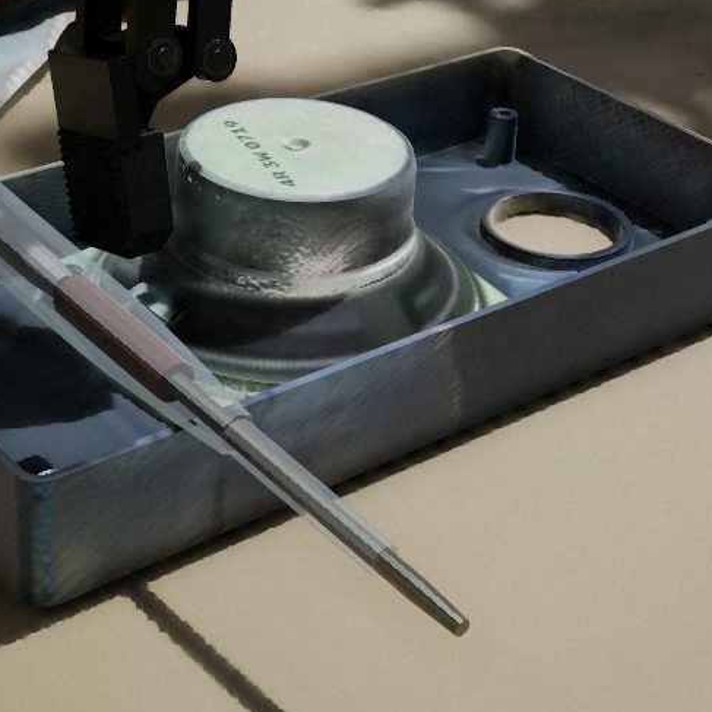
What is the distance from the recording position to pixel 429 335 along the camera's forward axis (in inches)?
10.38

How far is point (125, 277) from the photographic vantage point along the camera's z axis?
288mm

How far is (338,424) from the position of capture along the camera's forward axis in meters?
0.259

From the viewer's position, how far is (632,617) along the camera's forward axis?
0.245 meters

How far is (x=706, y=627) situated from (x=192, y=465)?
0.074 meters

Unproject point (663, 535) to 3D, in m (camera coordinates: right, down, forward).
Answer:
(0.045, 0.027, 0.262)

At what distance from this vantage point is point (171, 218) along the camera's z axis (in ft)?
0.879

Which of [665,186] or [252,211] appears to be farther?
[665,186]

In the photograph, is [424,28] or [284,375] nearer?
[284,375]

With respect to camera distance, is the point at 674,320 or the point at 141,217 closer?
the point at 141,217

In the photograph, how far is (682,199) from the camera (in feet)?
1.110

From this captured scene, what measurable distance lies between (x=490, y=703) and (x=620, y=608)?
0.028m

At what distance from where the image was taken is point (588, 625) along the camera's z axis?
0.243 meters

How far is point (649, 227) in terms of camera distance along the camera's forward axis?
1.117 ft

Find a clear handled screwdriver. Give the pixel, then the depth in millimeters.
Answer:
[164,380], 235 millimeters

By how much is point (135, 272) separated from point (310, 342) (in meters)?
0.034

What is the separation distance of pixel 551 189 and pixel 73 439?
0.122 metres

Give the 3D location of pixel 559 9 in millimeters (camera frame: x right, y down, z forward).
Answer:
(51, -87, 442)
